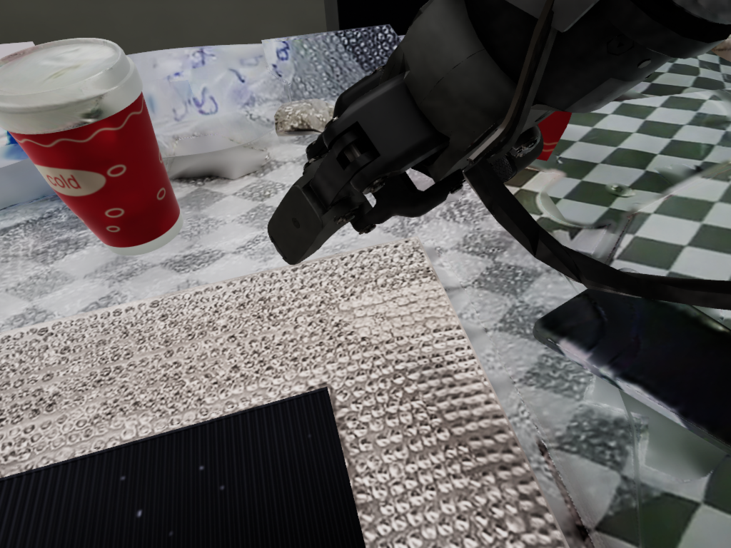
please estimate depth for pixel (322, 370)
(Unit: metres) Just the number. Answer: 0.238
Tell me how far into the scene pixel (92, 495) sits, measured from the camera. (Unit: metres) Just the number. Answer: 0.196
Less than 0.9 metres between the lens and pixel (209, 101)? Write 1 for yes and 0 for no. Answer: 1
